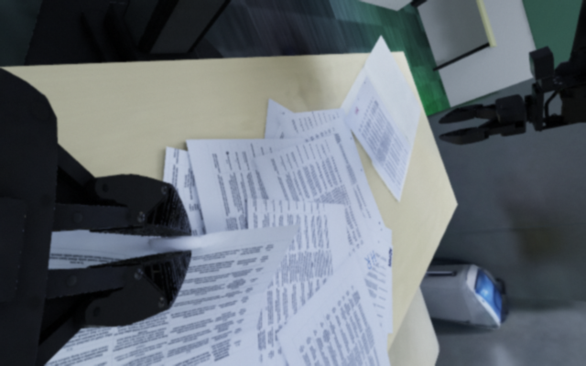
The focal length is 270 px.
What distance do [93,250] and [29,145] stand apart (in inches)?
5.84

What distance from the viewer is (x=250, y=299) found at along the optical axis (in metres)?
0.303

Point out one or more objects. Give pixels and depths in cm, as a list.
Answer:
- white folder (387, 80): 79.3 cm
- printed sheet (235, 182): 35.3 cm

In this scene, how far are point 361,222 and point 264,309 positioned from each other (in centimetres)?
26.7

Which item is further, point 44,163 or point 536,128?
point 536,128

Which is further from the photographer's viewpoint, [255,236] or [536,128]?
[536,128]

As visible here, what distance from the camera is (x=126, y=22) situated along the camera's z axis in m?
0.634

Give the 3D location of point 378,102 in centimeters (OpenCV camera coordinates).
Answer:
(22.9, -21.7, 71.8)

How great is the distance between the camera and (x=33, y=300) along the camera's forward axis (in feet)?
0.199

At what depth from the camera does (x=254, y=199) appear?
362 millimetres

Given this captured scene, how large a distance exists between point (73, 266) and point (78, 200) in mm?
120

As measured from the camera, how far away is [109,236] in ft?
0.581

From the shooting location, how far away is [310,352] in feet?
1.237

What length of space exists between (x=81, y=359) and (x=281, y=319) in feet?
0.697

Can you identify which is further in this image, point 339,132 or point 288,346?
point 339,132

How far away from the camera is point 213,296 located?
0.867 feet

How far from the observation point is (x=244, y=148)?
375 millimetres

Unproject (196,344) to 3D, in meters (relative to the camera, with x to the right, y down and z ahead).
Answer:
(-0.100, 0.168, 0.278)
